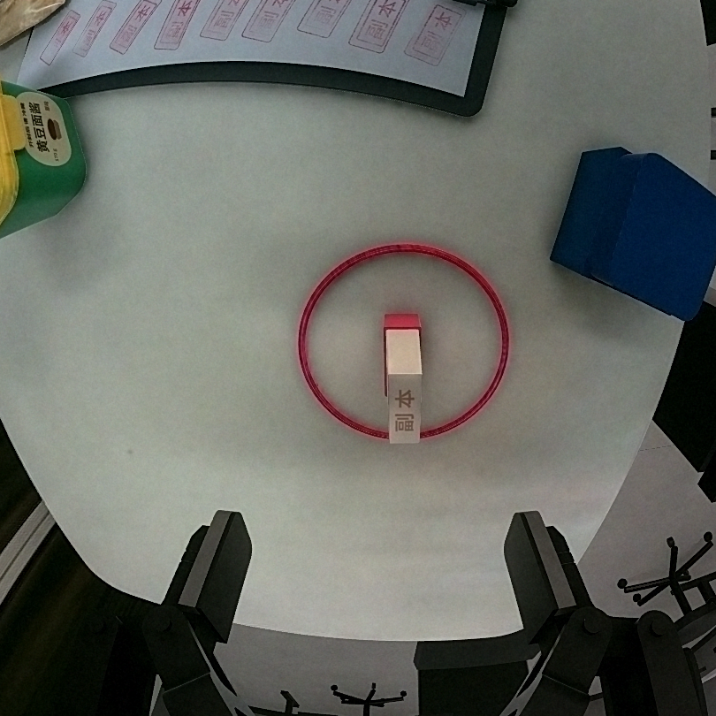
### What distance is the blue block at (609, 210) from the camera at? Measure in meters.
0.122 meters.

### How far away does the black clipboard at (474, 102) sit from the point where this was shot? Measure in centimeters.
14.2 centimeters.

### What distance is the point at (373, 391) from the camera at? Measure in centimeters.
21.5 centimeters.

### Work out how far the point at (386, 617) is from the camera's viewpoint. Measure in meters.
0.328 meters.

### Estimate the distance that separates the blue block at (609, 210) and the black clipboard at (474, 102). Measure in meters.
0.080 meters.

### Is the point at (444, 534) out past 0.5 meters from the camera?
No.

